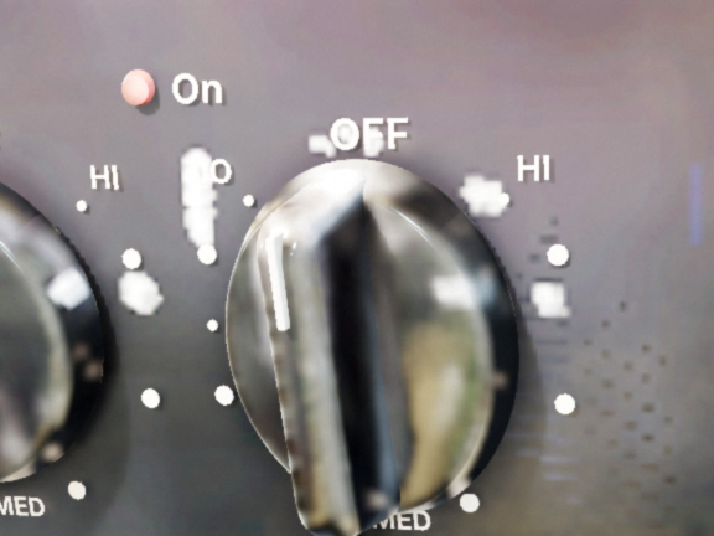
Question: Report the depth value at the stove knob at <15, 366>. Measure in cm. Answer in JSON.
Answer: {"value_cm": 53.3}

Question: In this picture, how far from the camera is the point at <376, 424> (cm)? Answer in JSON.
Answer: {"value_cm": 50.7}

Question: The point at <192, 371> to the stove knob at <15, 366>, how far (cm)? Answer in JSON.
Answer: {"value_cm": 3.0}

Question: I want to know how far the point at <311, 26> is from the camera. Measure in cm. Answer in JSON.
Answer: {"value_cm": 50.7}

Question: For this image, determine the depth of the point at <255, 508>. Measure in cm. Answer in JSON.
Answer: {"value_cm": 53.6}

Question: Give an estimate of the distance between the point at <282, 114> and the point at <376, 424>. Measure in cm. Answer in JSON.
Answer: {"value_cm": 5.3}

Question: Could you estimate how far the point at <192, 371> is from the camera (cm)? Answer in JSON.
Answer: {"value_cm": 53.3}

Question: What's the length of the vector from the point at <311, 26> to the point at <255, 508> (cm)? Answer in JSON.
Answer: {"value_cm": 8.5}

